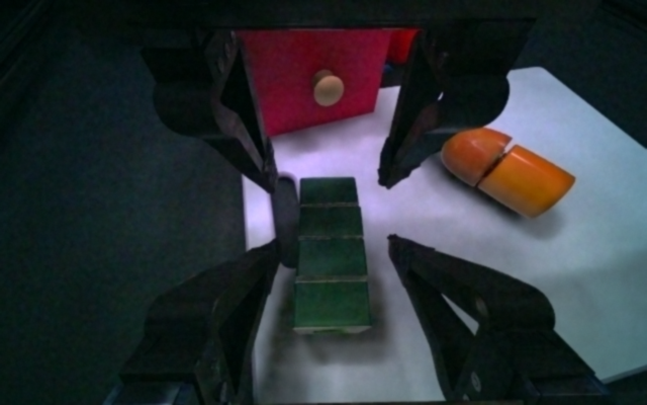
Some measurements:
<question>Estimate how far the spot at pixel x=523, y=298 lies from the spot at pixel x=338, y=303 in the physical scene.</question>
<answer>about 7.2 cm</answer>
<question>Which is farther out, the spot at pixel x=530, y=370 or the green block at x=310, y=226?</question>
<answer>the green block at x=310, y=226</answer>
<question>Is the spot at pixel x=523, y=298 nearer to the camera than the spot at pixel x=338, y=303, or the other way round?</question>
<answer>the spot at pixel x=523, y=298</answer>
